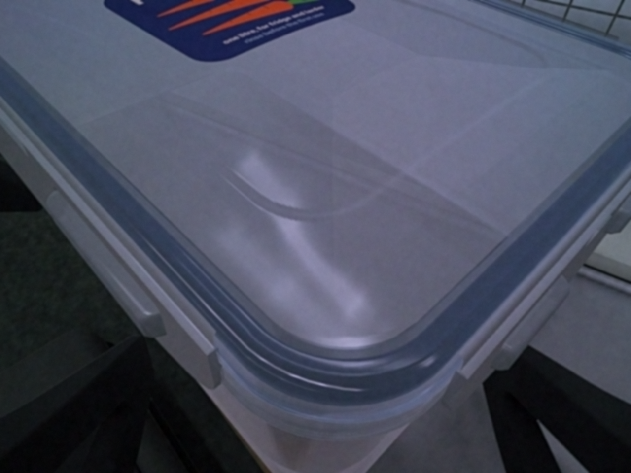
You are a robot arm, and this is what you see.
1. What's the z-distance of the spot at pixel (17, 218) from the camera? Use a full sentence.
Relative to the camera, the spot at pixel (17, 218) sits at a depth of 105.3cm.
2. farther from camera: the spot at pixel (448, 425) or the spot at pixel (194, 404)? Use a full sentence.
From the camera's viewpoint, the farther of the spot at pixel (448, 425) and the spot at pixel (194, 404) is the spot at pixel (194, 404).
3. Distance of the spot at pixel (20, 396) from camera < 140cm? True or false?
true
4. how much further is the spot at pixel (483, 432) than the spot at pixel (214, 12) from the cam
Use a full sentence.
The depth gap between the spot at pixel (214, 12) and the farther spot at pixel (483, 432) is 4.4cm.
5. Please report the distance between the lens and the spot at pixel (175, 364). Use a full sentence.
Looking through the camera, the spot at pixel (175, 364) is about 82.7cm away.
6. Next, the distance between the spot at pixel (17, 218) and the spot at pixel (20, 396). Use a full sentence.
The distance separating the spot at pixel (17, 218) and the spot at pixel (20, 396) is roughly 59.5cm.
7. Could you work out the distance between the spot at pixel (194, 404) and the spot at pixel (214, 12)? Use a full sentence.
The distance of the spot at pixel (194, 404) from the spot at pixel (214, 12) is about 77.1cm.
